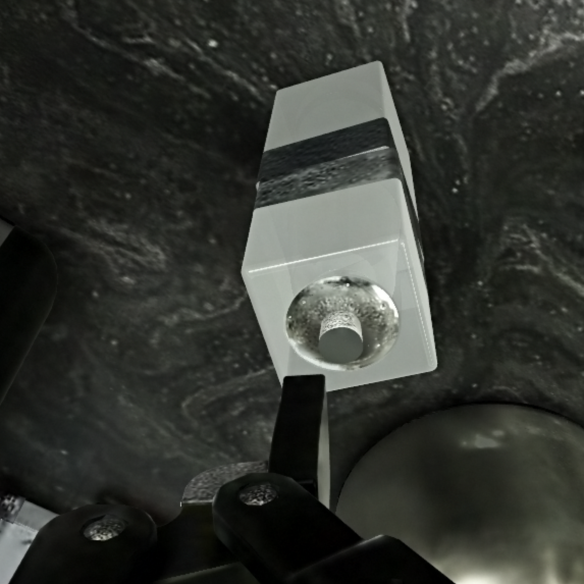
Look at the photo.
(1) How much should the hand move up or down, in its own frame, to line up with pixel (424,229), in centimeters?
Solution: 3.0 centimeters down
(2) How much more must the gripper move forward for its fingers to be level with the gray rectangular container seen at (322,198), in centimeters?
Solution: 10.3 centimeters
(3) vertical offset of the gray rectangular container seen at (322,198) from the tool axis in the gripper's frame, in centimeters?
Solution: 1.5 centimeters up
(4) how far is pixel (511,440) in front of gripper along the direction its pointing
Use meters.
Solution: 0.220 meters
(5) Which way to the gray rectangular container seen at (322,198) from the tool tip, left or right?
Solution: Left
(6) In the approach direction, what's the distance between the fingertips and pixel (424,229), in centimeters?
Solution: 23.4 centimeters
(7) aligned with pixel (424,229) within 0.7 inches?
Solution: No
